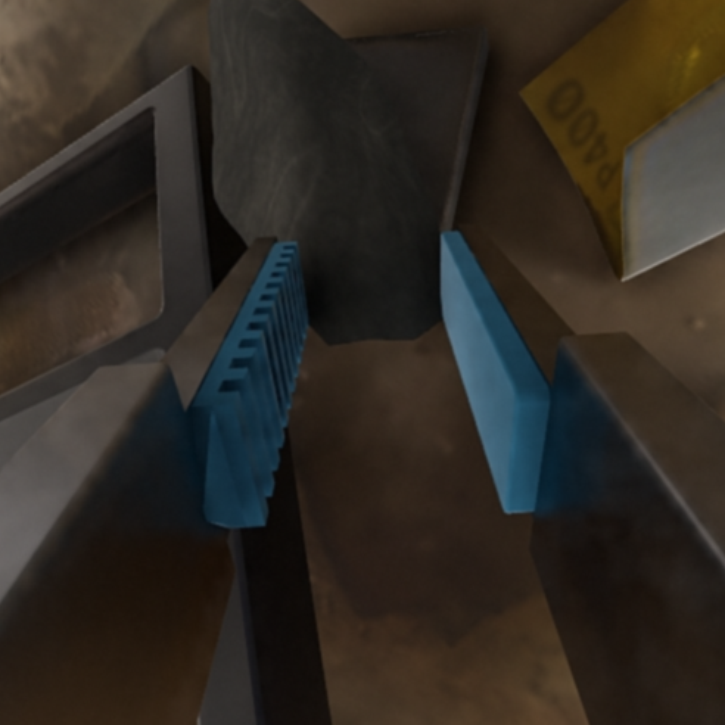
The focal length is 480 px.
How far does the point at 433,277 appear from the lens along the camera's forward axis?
0.089m

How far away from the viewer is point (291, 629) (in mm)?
92

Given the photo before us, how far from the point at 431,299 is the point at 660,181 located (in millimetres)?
48

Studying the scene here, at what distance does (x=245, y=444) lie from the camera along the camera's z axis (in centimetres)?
4.7

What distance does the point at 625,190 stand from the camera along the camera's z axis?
83 mm

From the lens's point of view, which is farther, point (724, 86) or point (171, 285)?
point (171, 285)

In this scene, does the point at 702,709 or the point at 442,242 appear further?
the point at 442,242

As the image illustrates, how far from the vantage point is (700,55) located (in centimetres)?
11.2

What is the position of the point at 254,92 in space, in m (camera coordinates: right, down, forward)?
(-0.023, -0.059, 0.102)

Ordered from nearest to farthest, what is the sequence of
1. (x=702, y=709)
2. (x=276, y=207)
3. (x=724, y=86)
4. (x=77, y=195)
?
(x=702, y=709)
(x=724, y=86)
(x=276, y=207)
(x=77, y=195)

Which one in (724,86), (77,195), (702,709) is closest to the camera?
(702,709)

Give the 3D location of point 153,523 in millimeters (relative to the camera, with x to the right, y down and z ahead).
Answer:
(-15, 12, 36)

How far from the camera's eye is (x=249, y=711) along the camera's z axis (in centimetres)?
8.1

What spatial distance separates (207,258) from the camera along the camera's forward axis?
11.0cm

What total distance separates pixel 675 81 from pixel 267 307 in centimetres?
12.4

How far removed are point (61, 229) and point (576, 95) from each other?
167 mm

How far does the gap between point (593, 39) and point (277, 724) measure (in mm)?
162

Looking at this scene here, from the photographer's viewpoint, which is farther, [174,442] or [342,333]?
[342,333]

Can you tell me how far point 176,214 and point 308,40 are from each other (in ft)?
0.167

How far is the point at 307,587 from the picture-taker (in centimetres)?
10.0

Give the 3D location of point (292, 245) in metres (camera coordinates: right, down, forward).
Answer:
(-0.012, -0.020, 0.081)

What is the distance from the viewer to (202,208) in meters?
0.116

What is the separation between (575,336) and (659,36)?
4.85 inches
